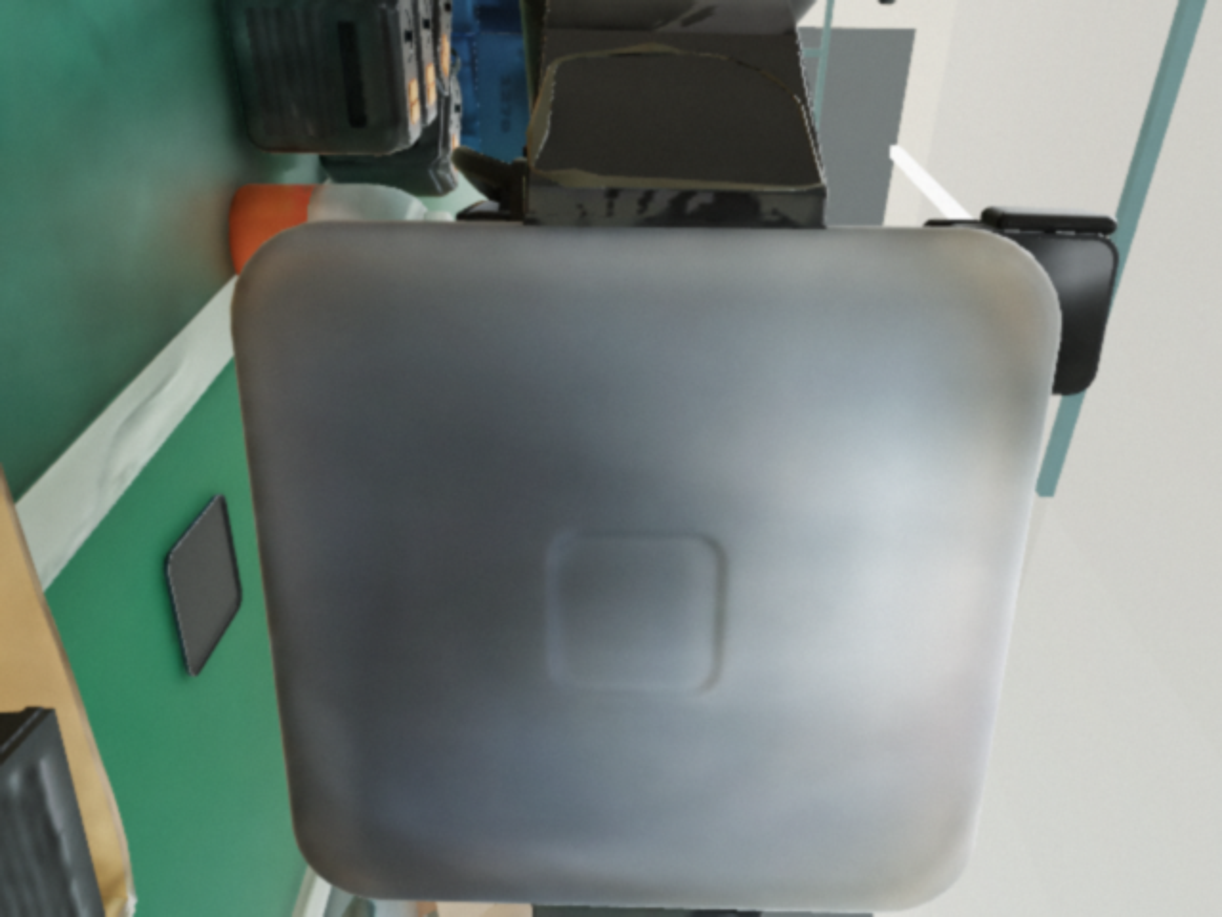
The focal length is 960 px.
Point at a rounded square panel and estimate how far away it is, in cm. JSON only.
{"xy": [505, 658], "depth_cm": 9.5}
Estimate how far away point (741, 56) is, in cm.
9.2
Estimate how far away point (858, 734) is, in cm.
9.7
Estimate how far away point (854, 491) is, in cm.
8.9
